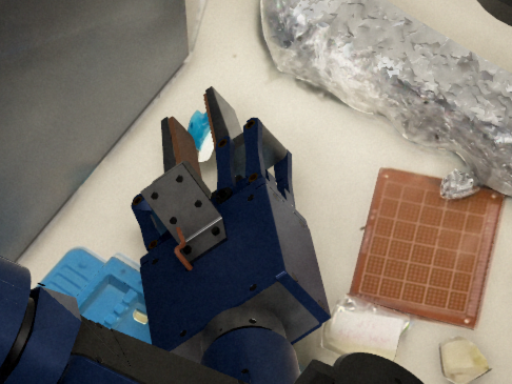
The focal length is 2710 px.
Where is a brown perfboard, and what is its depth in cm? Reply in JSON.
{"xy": [416, 228], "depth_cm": 150.7}
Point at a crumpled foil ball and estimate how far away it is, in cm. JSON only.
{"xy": [465, 183], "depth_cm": 151.0}
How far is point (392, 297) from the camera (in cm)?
148.4
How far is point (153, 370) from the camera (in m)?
1.163
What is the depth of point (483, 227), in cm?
150.7
